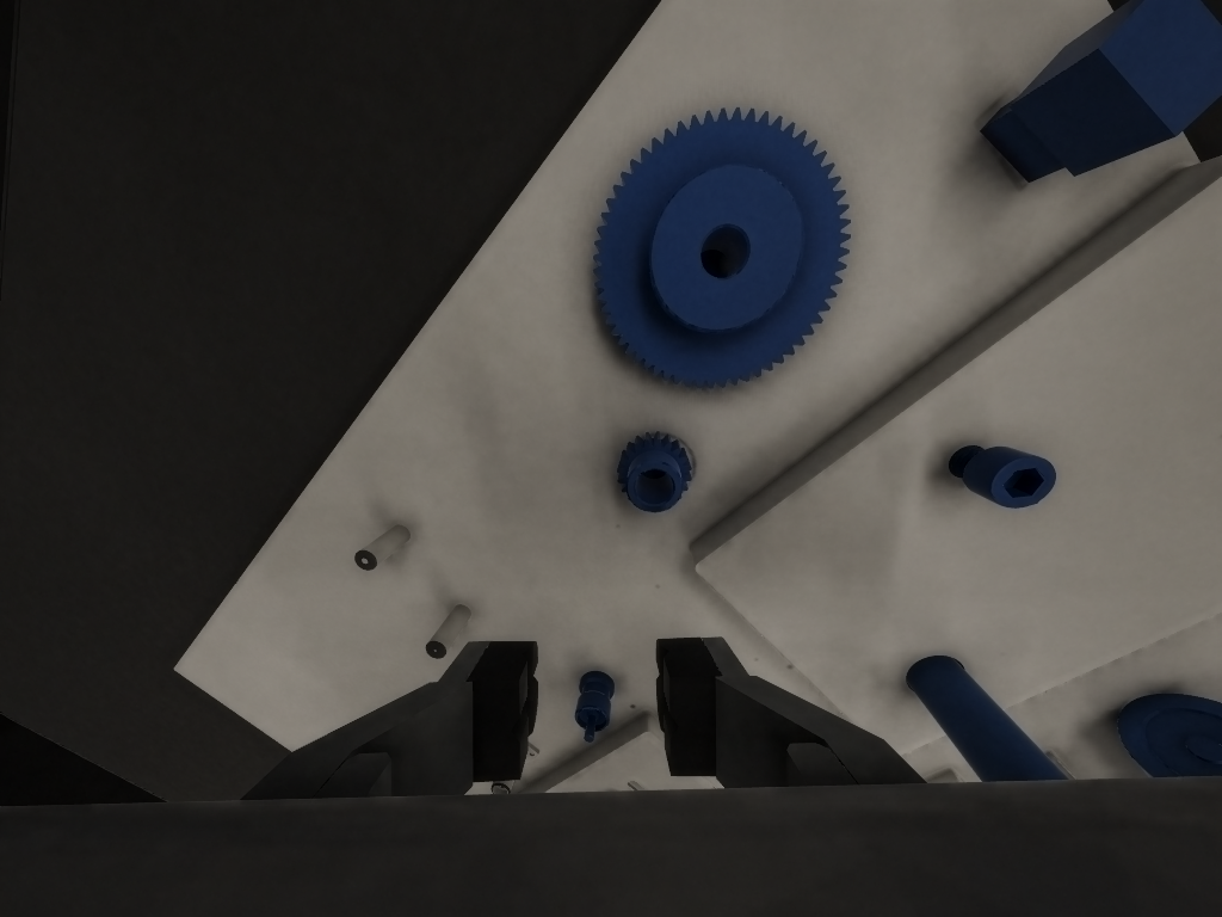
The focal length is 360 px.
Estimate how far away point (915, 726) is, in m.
0.12
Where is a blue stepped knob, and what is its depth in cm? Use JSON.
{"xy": [592, 715], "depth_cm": 13.5}
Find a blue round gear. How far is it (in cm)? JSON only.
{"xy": [772, 207], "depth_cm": 7.7}
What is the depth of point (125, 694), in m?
0.20
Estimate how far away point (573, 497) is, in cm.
12.5
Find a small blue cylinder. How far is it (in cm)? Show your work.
Pixel: (1022, 480)
Edge pixels: (992, 501), (1010, 447)
Apparent size = √((1010 - 992)² + (501 - 447)²) = 57 px
True size ≈ 1.3 cm
Depth = focal length · true size / apparent size = 360 · 1.3 / 57 = 8.2 cm
